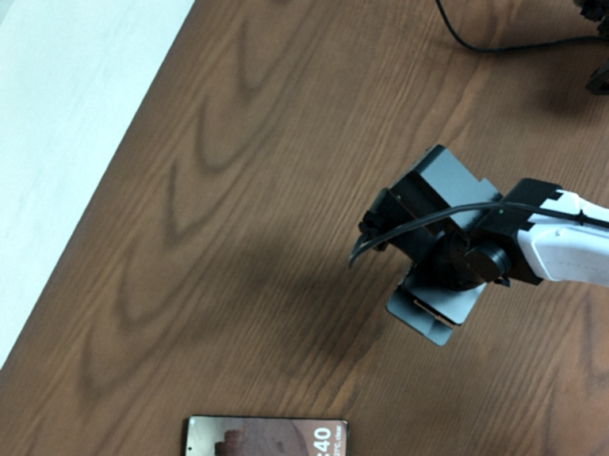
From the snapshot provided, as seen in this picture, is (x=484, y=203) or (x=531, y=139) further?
(x=531, y=139)

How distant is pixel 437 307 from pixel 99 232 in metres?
0.447

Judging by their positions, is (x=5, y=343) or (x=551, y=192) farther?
(x=5, y=343)

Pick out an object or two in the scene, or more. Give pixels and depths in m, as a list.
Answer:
- black charging cable [479,51]: 2.179 m

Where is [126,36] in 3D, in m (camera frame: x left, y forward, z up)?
(0.188, 2.091, 0.203)

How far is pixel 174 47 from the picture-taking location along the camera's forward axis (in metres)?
2.223

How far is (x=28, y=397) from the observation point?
200.0 cm

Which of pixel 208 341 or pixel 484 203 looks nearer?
pixel 484 203

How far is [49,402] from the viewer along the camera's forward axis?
1.995m

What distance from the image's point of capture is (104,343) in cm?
202.7

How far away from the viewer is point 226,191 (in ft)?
6.943

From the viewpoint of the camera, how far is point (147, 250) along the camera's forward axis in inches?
82.02

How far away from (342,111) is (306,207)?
0.129 m

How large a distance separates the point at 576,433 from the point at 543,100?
0.402 metres

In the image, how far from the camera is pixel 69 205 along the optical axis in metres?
2.072

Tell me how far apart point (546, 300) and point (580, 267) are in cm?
41.6

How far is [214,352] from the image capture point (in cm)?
201.3

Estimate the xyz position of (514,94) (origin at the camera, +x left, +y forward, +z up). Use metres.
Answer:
(-0.229, 2.158, 0.146)
